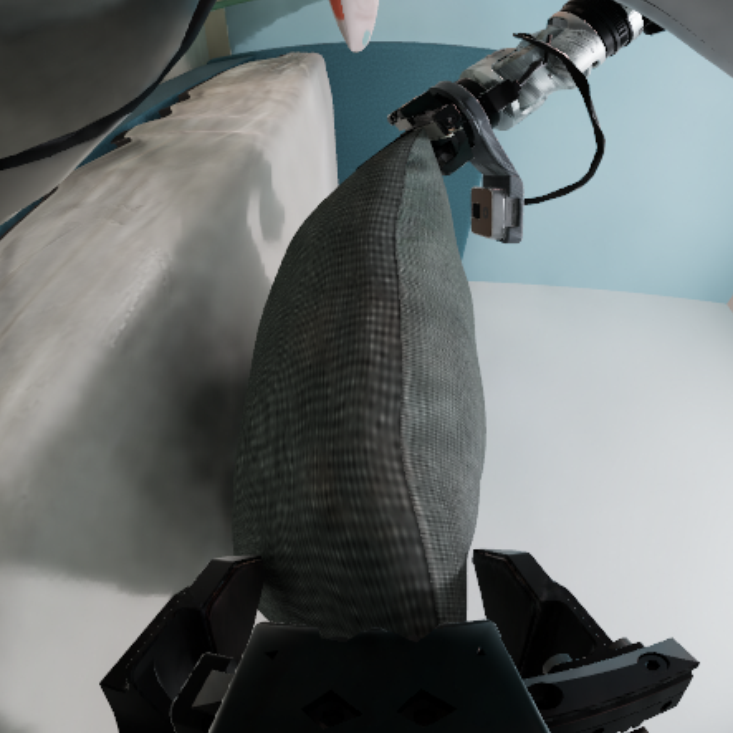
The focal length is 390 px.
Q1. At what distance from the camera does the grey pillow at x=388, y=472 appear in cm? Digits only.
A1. 10.3

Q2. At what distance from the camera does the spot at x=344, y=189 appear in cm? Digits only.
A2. 21.1

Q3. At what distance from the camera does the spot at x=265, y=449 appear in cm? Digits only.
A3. 13.8

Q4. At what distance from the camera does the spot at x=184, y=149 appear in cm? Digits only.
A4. 30.7

